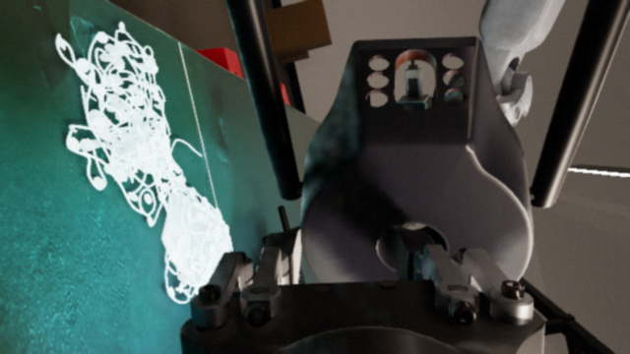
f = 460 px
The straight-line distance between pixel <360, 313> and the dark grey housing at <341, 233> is 92 mm.
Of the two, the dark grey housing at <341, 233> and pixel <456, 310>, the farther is the dark grey housing at <341, 233>.
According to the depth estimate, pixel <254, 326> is 117 mm from the camera.
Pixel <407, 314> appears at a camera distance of 120 mm.
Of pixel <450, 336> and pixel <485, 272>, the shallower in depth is pixel <450, 336>.
